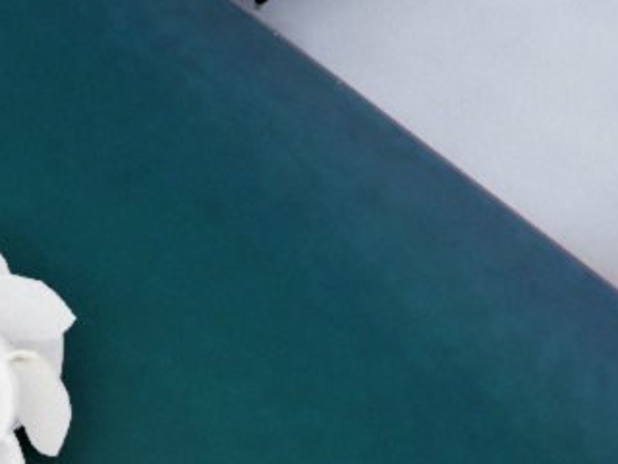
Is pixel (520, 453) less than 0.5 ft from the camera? no
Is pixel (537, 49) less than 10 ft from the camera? yes
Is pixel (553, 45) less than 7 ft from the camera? yes
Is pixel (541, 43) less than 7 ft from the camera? yes
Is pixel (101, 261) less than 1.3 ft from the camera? yes
